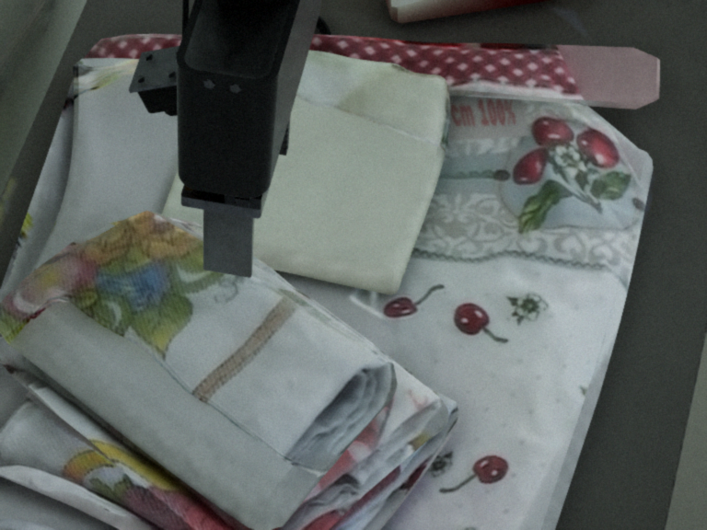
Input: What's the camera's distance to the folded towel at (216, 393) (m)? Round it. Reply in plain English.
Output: I'd say 1.4 metres.
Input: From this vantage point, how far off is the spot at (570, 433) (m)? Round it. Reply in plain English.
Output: That's 1.4 metres.
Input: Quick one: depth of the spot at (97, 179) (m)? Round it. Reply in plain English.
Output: I'd estimate 1.6 metres.
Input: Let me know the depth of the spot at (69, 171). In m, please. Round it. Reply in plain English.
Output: About 1.6 metres.
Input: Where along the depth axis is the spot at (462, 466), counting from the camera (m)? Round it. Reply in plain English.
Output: About 1.4 metres.
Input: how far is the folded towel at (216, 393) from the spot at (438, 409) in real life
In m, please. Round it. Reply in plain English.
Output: About 0.1 metres, straight-line.
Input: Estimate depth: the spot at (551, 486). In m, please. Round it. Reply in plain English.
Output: Its depth is about 1.4 metres.
